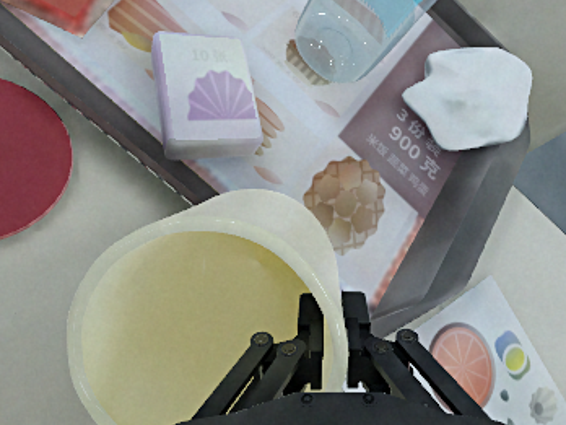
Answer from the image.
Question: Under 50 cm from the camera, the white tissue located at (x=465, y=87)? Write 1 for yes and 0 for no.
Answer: 1

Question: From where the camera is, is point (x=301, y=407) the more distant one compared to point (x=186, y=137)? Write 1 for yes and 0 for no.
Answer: 0

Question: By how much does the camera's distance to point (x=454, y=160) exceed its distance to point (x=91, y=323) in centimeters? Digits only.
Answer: 18.8

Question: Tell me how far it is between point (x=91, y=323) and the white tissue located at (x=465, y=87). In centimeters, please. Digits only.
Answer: 29.6

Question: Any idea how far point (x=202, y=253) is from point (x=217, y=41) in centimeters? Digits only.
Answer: 12.6

